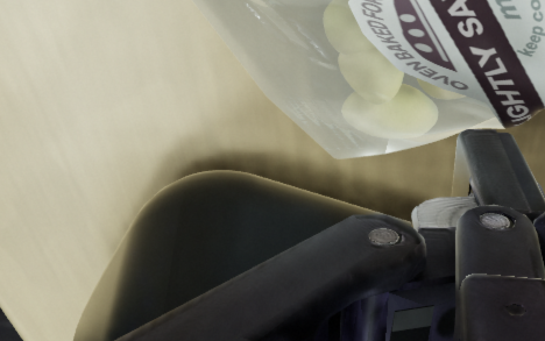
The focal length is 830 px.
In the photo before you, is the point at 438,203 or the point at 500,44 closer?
the point at 438,203

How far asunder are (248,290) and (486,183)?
0.179ft

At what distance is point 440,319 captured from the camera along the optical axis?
12.4cm

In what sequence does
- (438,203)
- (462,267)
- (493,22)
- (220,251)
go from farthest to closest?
(220,251)
(493,22)
(438,203)
(462,267)

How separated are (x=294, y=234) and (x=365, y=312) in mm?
88

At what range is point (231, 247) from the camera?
200 mm

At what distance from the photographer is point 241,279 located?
0.362 ft

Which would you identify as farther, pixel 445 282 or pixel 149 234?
pixel 149 234

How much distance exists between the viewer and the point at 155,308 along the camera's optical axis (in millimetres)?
191

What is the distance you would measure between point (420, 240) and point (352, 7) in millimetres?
65

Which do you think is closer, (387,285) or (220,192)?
(387,285)

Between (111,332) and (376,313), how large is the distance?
9.5 cm

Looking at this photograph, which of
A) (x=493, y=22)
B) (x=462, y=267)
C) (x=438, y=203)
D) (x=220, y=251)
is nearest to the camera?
(x=462, y=267)

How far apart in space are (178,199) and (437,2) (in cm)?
8.5

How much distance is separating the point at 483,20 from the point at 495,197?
46mm

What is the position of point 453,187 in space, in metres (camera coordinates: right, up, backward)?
(0.037, -0.004, -0.170)

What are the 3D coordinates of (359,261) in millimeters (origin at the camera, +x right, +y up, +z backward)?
(12, -13, -115)

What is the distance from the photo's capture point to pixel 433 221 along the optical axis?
13.6 centimetres

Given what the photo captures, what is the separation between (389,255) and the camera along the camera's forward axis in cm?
11.7

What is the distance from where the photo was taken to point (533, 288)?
10.2cm

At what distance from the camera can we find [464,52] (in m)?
0.172

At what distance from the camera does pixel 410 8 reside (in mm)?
164

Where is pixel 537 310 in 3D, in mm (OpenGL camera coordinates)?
(32, -17, -97)
